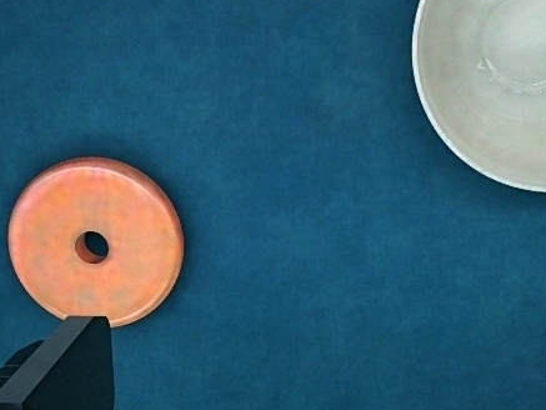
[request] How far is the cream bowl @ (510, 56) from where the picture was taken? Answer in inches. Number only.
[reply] 14
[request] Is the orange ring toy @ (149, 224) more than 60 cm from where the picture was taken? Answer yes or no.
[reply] No.
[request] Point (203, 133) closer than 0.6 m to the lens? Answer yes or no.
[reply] Yes.
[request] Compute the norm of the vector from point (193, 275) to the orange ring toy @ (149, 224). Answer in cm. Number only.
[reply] 4
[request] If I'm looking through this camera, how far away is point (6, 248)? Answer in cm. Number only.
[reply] 40
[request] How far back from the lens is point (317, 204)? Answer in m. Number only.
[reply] 0.38
